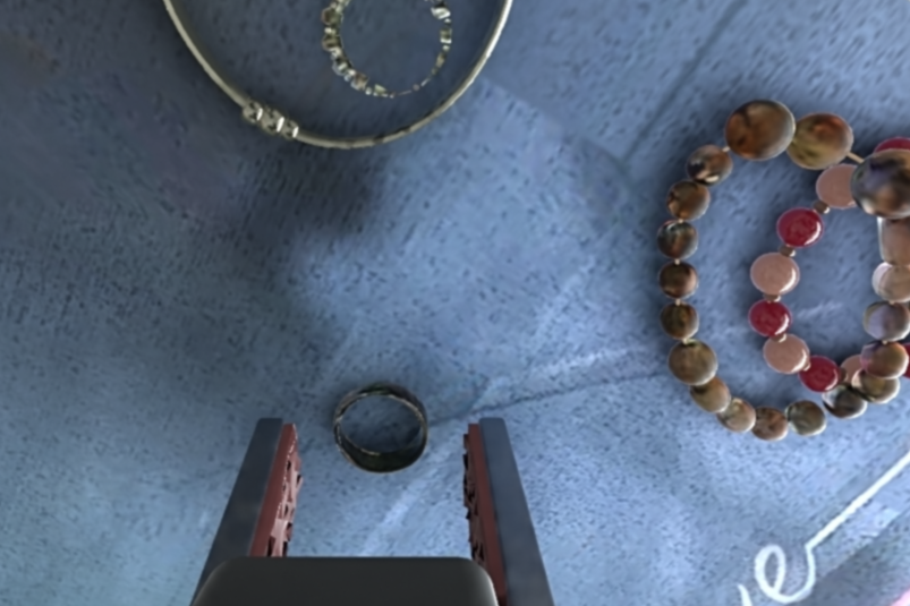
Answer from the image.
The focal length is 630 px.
width of the metal ring near x=349, y=450 - 0.021m
depth at the metal ring near x=349, y=450 - 0.142m
